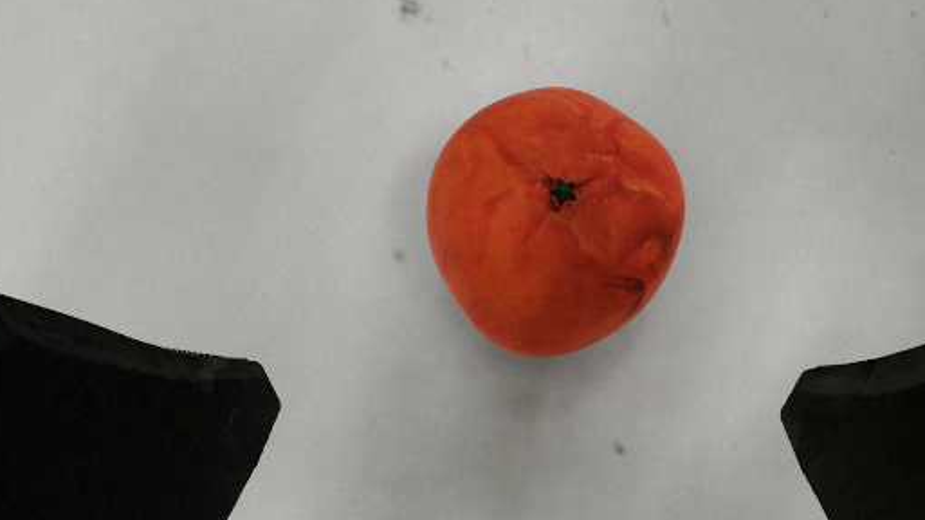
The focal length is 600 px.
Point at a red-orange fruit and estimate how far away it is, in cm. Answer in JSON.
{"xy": [527, 248], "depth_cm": 12.1}
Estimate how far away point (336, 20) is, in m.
0.198
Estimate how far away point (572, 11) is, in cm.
19.7
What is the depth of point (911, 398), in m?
0.066
